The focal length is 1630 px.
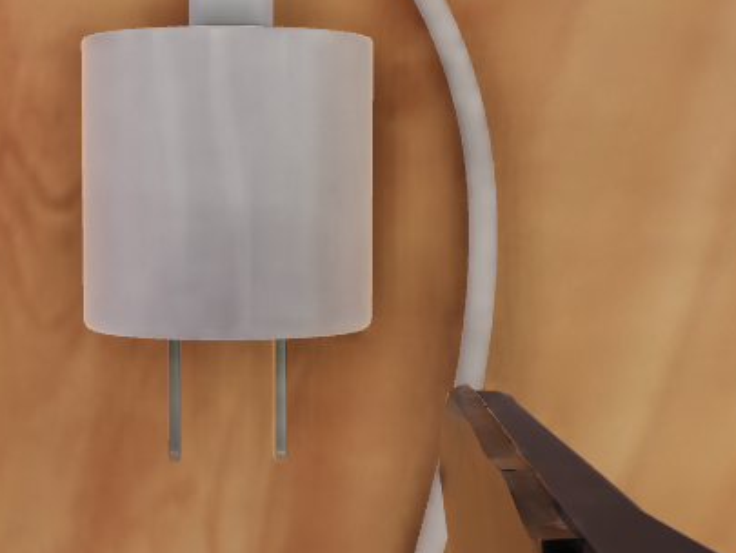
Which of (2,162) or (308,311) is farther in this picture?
(2,162)

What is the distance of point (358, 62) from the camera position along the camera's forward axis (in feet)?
0.615

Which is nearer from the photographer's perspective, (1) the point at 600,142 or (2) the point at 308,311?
(2) the point at 308,311

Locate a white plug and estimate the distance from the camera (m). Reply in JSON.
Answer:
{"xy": [242, 180], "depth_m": 0.178}

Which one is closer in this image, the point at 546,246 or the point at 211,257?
the point at 211,257

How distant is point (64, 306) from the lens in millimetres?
219

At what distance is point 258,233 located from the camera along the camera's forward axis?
179mm

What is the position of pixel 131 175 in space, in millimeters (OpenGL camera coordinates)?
(-26, 11, -181)

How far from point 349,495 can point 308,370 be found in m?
0.017

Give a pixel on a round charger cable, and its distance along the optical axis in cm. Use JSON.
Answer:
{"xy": [477, 337], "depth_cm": 20.0}

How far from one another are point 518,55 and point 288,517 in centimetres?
6.7

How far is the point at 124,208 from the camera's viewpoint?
0.182 metres

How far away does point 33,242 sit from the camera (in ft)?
0.721

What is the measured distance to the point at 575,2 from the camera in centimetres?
20.3

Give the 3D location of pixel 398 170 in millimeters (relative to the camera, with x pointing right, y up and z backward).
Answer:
(4, 14, -209)

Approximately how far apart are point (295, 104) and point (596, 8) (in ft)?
0.148

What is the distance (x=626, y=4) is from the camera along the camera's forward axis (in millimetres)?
202

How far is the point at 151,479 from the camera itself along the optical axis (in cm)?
21.8
